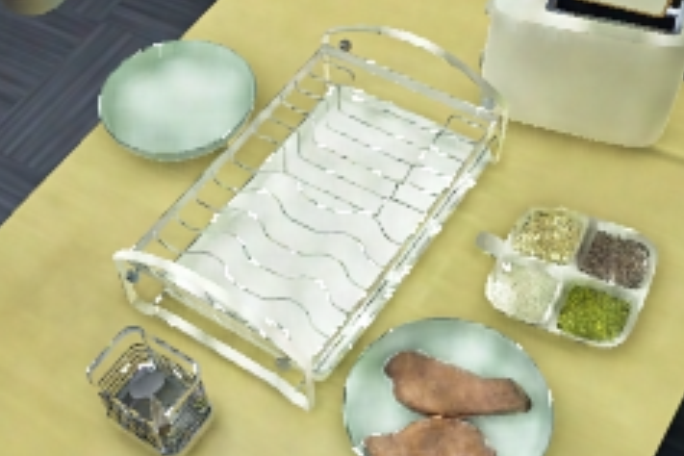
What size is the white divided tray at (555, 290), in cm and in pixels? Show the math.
Actual size ≈ 18.4 cm
Opposite edges: (476, 243), (643, 298)
Size in pixels = sqrt((643 - 476)^2 + (298 - 243)^2) = 176 px
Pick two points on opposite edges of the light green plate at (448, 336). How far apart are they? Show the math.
Actual size ≈ 20.9 cm
Opposite edges: (343, 412), (554, 412)
Size in pixels = 554 - 343 = 211 px
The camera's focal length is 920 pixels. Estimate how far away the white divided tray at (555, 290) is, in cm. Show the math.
Depth = focal length * actual size / size in pixels = 920 * 18.4 / 176 = 96.2 cm
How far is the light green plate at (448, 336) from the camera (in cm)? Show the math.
Depth = focal length * actual size / size in pixels = 920 * 20.9 / 211 = 91.1 cm
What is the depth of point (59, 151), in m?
2.261
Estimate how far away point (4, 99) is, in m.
2.386
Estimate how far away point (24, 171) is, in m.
2.238
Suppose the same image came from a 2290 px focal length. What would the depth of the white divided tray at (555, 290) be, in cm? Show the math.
Depth = focal length * actual size / size in pixels = 2290 * 18.4 / 176 = 239.4 cm
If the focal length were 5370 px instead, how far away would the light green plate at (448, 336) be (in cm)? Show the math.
Depth = focal length * actual size / size in pixels = 5370 * 20.9 / 211 = 531.9 cm
